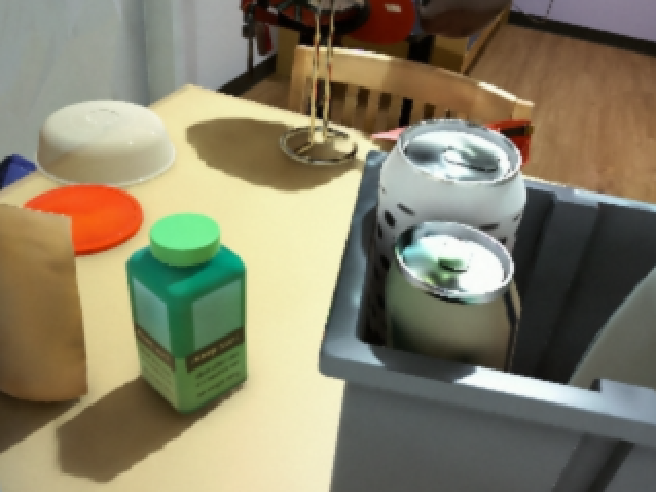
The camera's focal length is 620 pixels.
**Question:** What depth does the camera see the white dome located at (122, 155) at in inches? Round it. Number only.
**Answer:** 36

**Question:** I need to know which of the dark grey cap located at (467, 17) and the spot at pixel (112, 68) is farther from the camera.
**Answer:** spot at pixel (112, 68)

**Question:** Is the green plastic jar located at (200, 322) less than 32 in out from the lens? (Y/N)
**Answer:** Y

